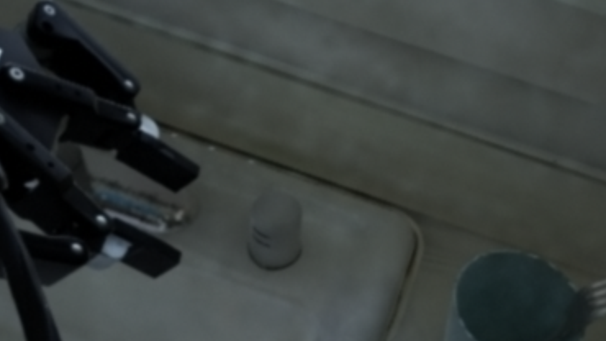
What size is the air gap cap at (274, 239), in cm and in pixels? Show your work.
Physical span ≈ 6.8 cm
Opposite edges: (273, 270), (276, 190)
Span in the image = √((276 - 273)² + (270 - 190)²) = 80 px
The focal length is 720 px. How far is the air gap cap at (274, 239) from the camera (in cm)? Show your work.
Distance = focal length · physical span / span in the image = 720 · 6.8 / 80 = 61.2 cm
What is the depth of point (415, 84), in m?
0.60
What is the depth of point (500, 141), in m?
0.61
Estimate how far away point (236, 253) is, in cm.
60.3
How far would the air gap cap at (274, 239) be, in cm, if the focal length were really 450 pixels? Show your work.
Distance = focal length · physical span / span in the image = 450 · 6.8 / 80 = 38.2 cm
